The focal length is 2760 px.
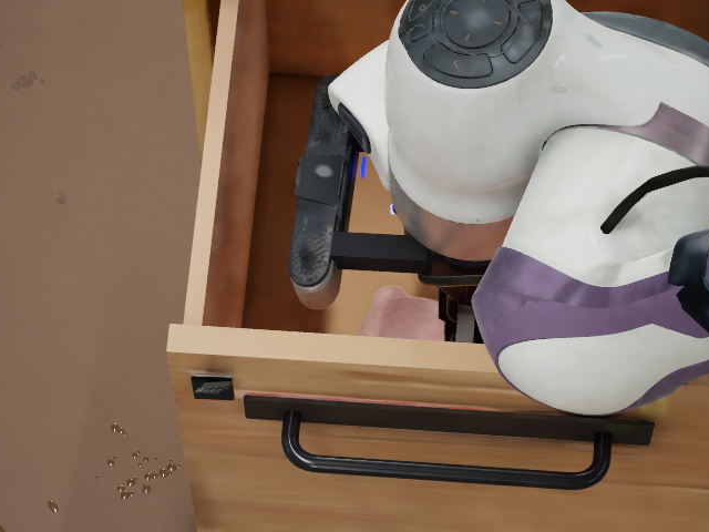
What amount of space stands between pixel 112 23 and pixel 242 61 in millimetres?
281

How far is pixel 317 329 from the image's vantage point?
5.583 ft

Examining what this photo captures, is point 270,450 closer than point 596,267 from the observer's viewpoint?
No

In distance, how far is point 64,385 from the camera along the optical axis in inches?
67.03

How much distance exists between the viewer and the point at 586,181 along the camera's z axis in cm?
125.6

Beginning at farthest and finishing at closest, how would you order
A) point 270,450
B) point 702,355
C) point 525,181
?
point 270,450, point 525,181, point 702,355

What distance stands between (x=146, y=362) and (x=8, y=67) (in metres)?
0.23

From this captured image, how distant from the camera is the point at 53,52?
5.883 ft

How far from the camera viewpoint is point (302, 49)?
1.74m

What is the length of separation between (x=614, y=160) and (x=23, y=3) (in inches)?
25.82

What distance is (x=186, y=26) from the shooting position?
59.74 inches

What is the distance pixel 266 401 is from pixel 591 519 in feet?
0.81

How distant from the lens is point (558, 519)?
1.57 metres

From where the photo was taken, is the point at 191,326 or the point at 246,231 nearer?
the point at 191,326

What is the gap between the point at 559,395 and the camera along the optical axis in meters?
1.26

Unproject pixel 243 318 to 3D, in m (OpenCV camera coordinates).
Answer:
(-0.069, 0.032, 1.705)

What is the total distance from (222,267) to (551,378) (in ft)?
1.03

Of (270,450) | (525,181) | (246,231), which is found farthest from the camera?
(246,231)

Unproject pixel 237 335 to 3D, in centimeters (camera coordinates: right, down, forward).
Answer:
(-5.8, 3.4, 137.1)

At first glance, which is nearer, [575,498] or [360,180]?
[575,498]

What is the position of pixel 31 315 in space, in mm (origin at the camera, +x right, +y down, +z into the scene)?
(-201, 31, 1721)

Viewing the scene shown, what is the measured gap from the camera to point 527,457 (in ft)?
4.84

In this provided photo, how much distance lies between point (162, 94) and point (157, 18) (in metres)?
0.06
